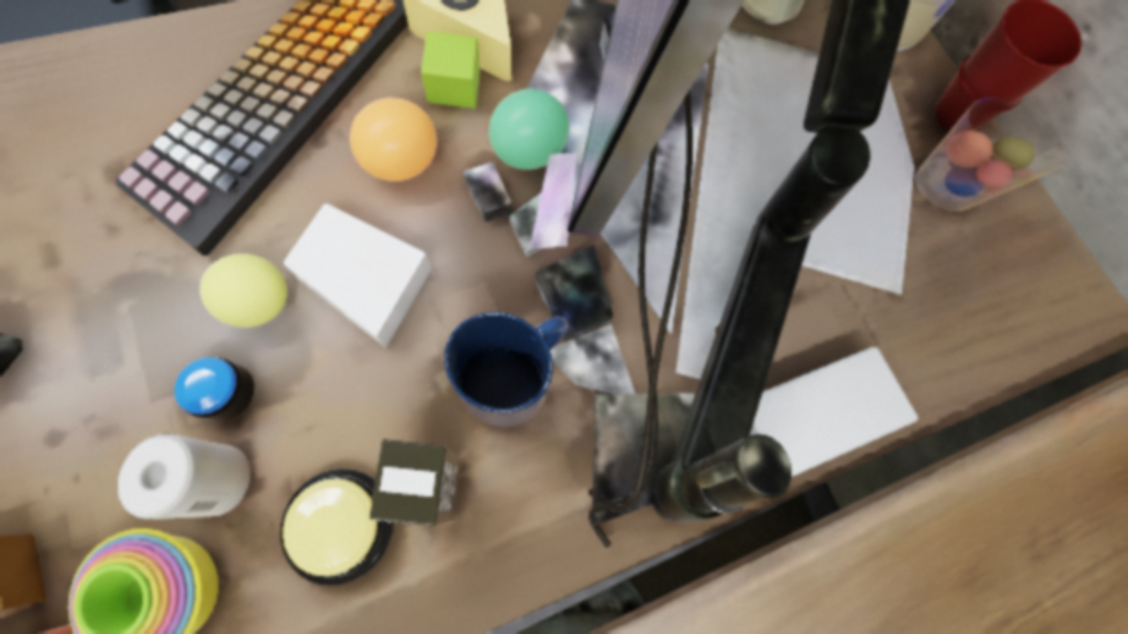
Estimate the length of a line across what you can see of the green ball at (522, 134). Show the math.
Physical size: about 7.7 cm
Edges: (499, 158), (557, 100)
Size in the image = sqrt((557 - 499)^2 + (158 - 100)^2) = 82 px
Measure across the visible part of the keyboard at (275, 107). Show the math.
Physical size: about 10.8 cm
Edges: (229, 67), (309, 136)
Size in the image = sqrt((309 - 229)^2 + (136 - 67)^2) = 106 px
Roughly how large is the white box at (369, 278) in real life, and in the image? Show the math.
Physical size: about 11.3 cm
Edges: (299, 238), (412, 303)
Size in the image = sqrt((412 - 299)^2 + (303 - 238)^2) = 130 px
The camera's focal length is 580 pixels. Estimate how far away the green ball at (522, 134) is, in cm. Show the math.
Distance = focal length * physical size / size in the image = 580 * 7.7 / 82 = 54.5 cm
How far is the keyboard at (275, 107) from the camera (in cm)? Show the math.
Distance = focal length * physical size / size in the image = 580 * 10.8 / 106 = 59.1 cm
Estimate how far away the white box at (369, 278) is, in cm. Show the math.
Distance = focal length * physical size / size in the image = 580 * 11.3 / 130 = 50.4 cm
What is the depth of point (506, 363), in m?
0.524
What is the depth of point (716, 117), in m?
0.634
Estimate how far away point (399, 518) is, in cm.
37.3
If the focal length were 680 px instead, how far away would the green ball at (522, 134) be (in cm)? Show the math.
Distance = focal length * physical size / size in the image = 680 * 7.7 / 82 = 63.9 cm
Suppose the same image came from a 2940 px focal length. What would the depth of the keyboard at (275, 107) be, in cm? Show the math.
Distance = focal length * physical size / size in the image = 2940 * 10.8 / 106 = 299.5 cm
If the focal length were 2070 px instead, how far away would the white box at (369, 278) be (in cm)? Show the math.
Distance = focal length * physical size / size in the image = 2070 * 11.3 / 130 = 179.9 cm
